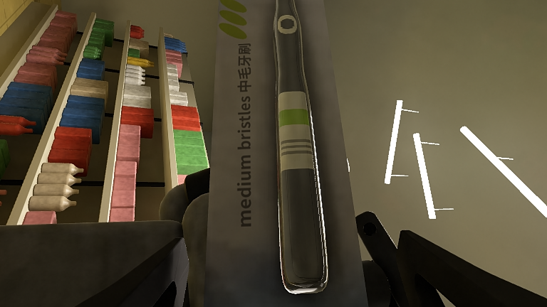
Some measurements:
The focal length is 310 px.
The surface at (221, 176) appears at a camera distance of 5 in.
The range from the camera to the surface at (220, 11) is 6 in.
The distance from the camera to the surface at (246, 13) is 6 in.
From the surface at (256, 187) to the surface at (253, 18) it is 4 in.
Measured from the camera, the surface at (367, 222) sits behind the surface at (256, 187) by 11 in.
